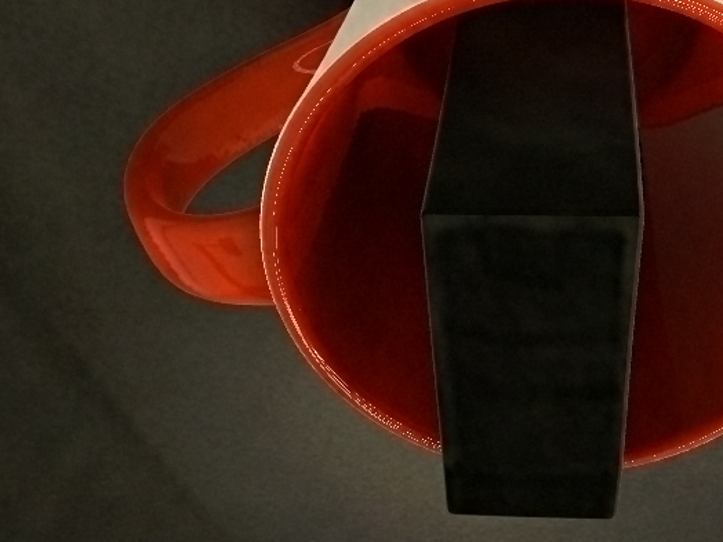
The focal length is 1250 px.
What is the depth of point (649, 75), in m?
0.282
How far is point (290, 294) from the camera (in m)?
0.190
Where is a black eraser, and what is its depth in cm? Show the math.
Position in the image: (560, 148)
Edges: (423, 257), (639, 257)
Size in the image = 639 - 423 = 216 px
Real size ~ 2.7 cm
Distance = focal length * real size / size in the image = 1250 * 2.7 / 216 = 15.6 cm
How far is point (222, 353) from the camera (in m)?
0.338
